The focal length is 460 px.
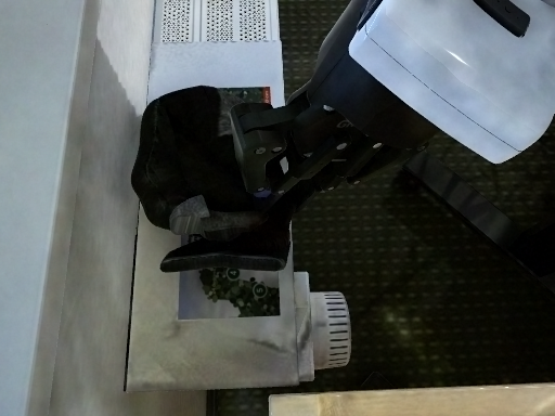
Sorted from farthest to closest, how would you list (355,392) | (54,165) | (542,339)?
1. (542,339)
2. (355,392)
3. (54,165)

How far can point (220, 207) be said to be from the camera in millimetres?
314

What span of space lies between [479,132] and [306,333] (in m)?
0.24

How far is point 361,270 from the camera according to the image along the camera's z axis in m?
0.98

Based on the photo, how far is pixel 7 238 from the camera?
7.21 inches

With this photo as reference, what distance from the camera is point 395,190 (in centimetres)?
105.2

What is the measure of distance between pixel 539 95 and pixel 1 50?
22.6 cm

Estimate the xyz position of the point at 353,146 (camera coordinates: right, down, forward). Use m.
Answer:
(0.045, -0.036, 0.268)

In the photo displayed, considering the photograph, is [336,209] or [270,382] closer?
[270,382]

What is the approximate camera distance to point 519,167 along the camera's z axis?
1.08m

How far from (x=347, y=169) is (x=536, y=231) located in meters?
0.70

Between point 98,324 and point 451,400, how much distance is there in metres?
0.20

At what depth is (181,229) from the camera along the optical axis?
0.974 feet

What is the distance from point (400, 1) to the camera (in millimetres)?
128

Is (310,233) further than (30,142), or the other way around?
(310,233)

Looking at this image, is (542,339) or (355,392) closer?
(355,392)

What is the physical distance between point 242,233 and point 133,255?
3.79 inches

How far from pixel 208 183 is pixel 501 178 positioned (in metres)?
0.94

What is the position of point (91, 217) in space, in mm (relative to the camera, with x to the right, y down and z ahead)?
(-109, 5, 270)

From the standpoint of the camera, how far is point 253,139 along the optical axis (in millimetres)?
226

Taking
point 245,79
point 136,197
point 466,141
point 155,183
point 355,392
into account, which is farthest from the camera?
point 245,79

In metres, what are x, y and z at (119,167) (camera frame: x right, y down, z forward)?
(-0.112, -0.029, 0.326)

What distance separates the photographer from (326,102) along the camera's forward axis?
21.9cm
